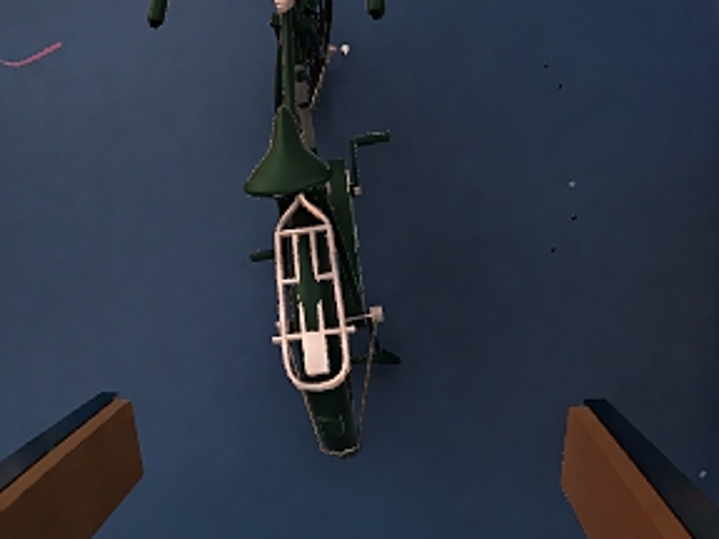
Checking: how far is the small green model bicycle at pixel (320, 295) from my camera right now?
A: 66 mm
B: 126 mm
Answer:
B
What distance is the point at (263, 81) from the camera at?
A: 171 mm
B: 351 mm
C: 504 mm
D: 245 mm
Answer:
D
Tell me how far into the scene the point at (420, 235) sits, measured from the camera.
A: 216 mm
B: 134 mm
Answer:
A
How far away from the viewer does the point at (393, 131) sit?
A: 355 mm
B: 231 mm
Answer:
B
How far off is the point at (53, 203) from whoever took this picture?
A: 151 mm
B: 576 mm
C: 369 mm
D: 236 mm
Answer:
D
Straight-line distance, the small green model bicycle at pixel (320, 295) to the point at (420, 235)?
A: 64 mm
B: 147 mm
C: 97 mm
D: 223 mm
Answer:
C
